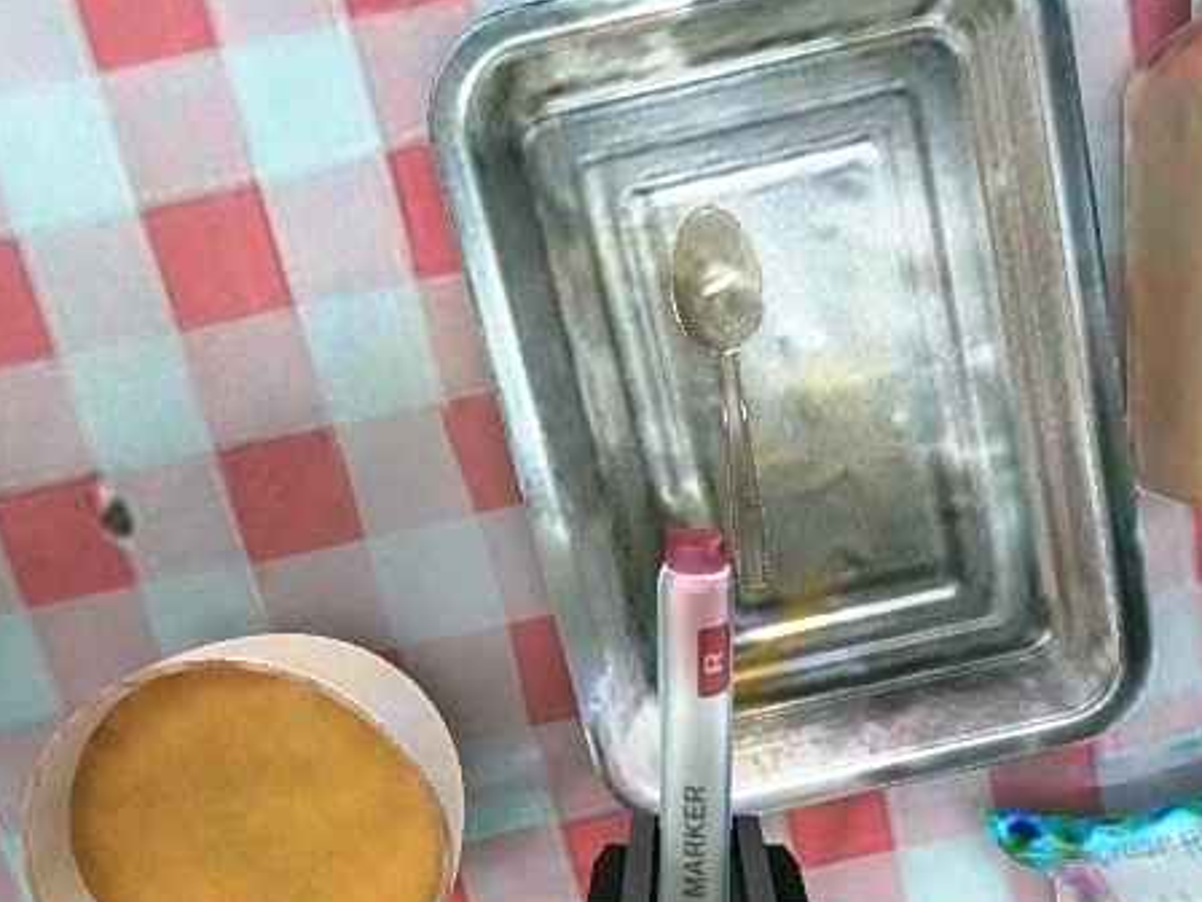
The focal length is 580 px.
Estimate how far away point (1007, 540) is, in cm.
20.4
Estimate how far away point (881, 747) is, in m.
0.192
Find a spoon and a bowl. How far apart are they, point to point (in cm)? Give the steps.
Spoon: at (709, 261), depth ≈ 19.0 cm
Bowl: at (245, 892), depth ≈ 17.2 cm
Offset across the image ≈ 23.6 cm
Depth offset = 19.0 − 17.2 = 1.8 cm
Total distance = √(offset across the image² + depth offset²) = √(23.6² + 1.8²) = 23.7 cm
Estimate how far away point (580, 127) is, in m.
0.185
